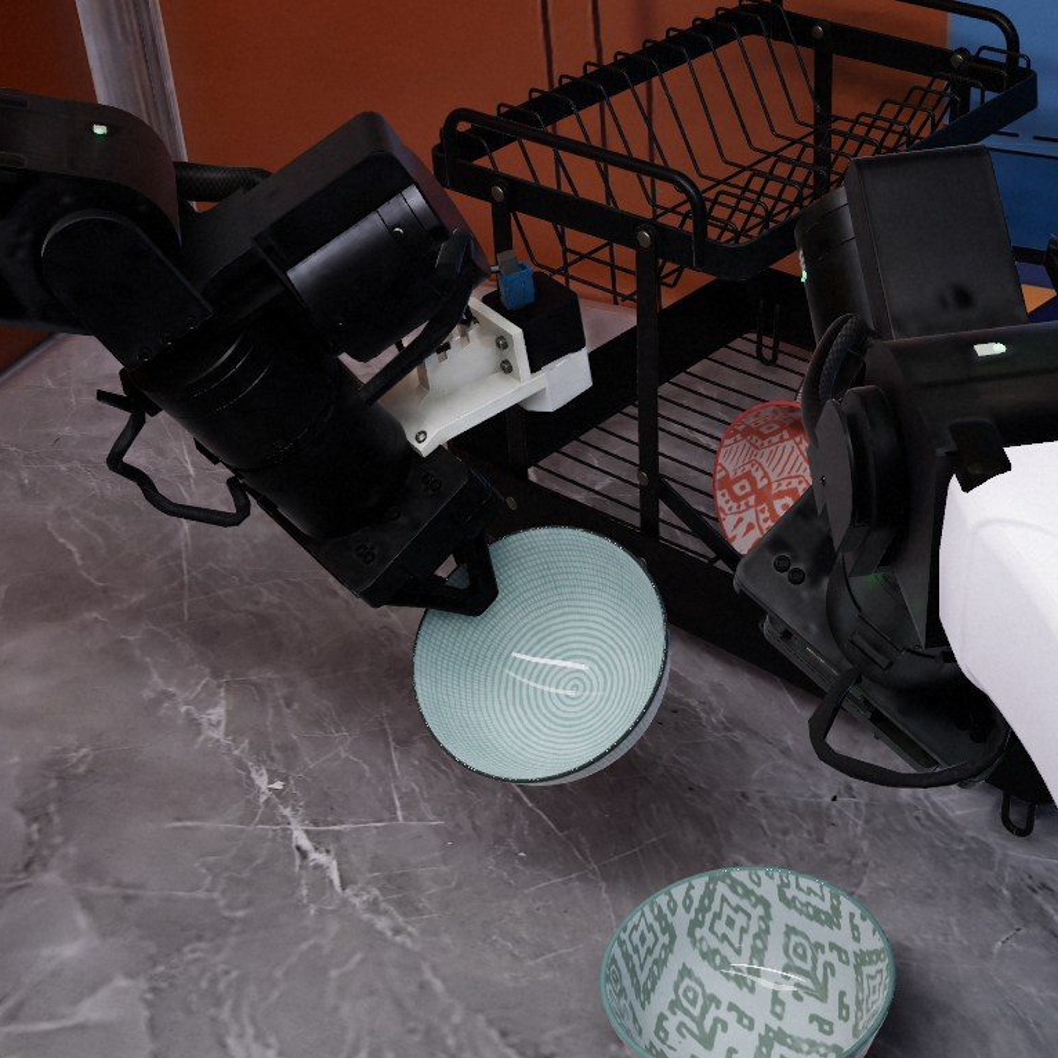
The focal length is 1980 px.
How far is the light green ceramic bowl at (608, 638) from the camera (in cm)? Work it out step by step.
Physical size ≈ 11.3 cm
Edge pixels: (451, 758), (639, 562)
Size in the image = √((639 − 451)² + (758 − 562)²) = 272 px
Depth = focal length × physical size ÷ size in the image = 1980 × 11.3 ÷ 272 = 82.3 cm
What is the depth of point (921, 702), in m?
0.62
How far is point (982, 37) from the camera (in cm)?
119.5
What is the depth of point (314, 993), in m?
0.87
